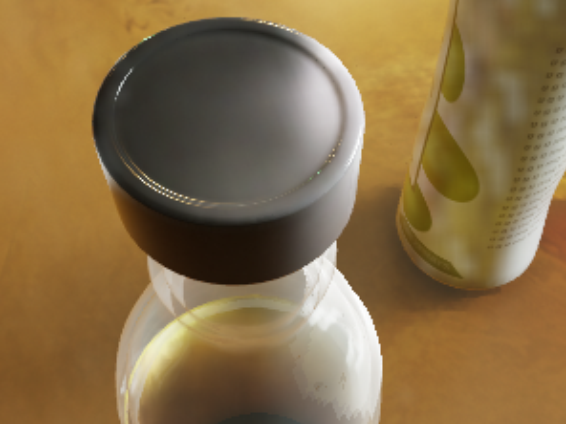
Question: What's the camera depth reading for the spray bottle located at (488, 191)? (in centimetres) Digits only.
Answer: 27.7

Question: depth check: the surface at (471, 241) beyond the surface at (565, 44)? Return a boolean.
Answer: True

Question: How far back from the lens is the surface at (486, 41)? (in centimetres) Digits only.
Answer: 23.2

Question: The surface at (303, 182): less than 30cm from camera? Return a boolean.
Answer: True

Question: Depth to the surface at (509, 180), please. (in centimetres) Digits only.
Answer: 27.1

Question: Let me know the depth of the surface at (419, 142). (in centimetres) Digits only.
Answer: 29.4

Question: What is the distance between the camera and the surface at (475, 281)? (in centimetres) Digits only.
Answer: 32.5

